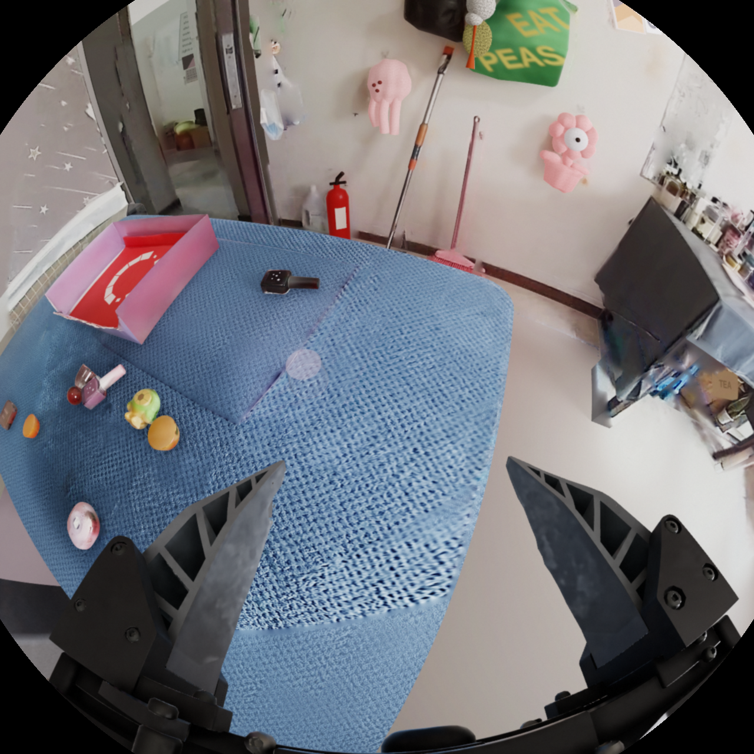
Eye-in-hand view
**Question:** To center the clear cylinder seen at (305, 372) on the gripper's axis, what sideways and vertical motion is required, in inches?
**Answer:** Left 3.0 inches and down 1.4 inches

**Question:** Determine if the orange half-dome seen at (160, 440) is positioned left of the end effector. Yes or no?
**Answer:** Yes

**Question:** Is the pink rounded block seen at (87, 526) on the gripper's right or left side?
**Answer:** Left

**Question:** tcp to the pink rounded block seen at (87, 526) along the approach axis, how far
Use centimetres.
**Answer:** 3.9 centimetres

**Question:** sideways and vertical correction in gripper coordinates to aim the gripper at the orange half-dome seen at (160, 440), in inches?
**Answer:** Left 9.3 inches and down 3.6 inches

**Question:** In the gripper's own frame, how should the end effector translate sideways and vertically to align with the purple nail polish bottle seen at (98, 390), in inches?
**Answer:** Left 14.8 inches and down 2.2 inches

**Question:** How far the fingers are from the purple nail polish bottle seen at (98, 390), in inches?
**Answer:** 16.5 inches

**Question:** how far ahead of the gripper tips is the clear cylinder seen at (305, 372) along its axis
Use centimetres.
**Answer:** 18.6 centimetres

